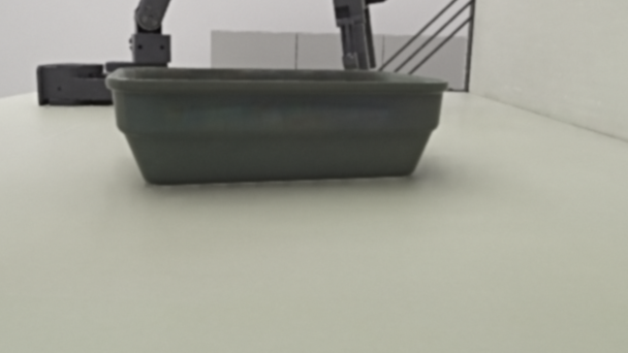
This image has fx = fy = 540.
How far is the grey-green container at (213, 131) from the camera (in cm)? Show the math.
True span ≈ 15.3 cm
Edges: (116, 126), (437, 126)
Span in the image = 437 − 116 = 321 px
Depth = focal length × true span ÷ span in the image = 540 × 15.3 ÷ 321 = 25.7 cm
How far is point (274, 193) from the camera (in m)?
0.247
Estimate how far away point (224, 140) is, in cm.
24.9
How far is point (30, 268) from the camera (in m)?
0.161
